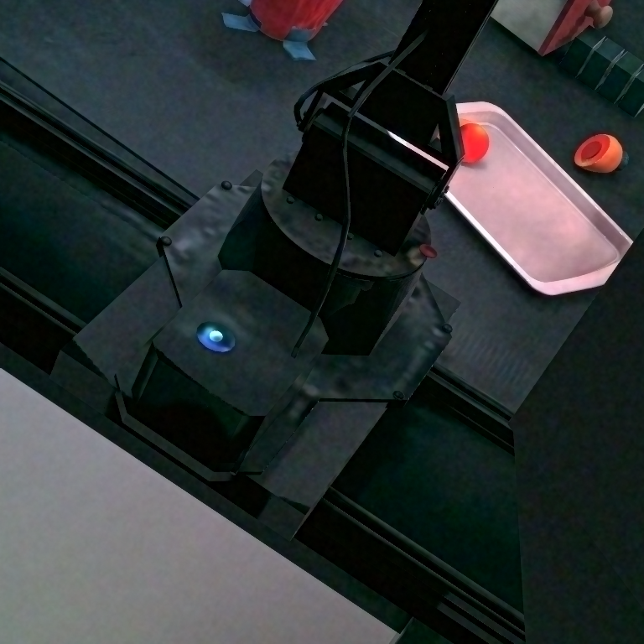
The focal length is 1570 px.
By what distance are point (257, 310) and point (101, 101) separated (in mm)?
324

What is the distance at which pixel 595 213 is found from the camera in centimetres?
137.6

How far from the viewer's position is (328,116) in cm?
101.8

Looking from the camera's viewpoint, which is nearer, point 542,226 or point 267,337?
point 267,337

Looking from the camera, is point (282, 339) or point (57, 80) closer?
point (282, 339)

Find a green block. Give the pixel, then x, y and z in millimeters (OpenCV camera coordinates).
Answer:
[630,71], at (299, -243, 1524)

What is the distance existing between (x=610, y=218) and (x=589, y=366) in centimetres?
60.9

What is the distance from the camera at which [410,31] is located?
98.6 cm

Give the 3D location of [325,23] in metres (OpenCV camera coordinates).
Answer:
(0.003, -0.276, 1.448)

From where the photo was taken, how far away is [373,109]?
3.284 ft

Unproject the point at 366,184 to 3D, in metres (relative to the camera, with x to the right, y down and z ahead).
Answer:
(0.029, -0.089, 1.017)

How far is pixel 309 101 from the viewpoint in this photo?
1.348m

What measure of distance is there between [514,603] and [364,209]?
10.90 inches

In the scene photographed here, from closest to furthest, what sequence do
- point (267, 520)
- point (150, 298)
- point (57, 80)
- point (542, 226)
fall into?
point (267, 520) < point (150, 298) < point (57, 80) < point (542, 226)

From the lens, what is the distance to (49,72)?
123.8 centimetres

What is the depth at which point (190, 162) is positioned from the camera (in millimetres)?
1227

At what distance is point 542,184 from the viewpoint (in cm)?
139.2

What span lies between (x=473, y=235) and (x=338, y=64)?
0.220m
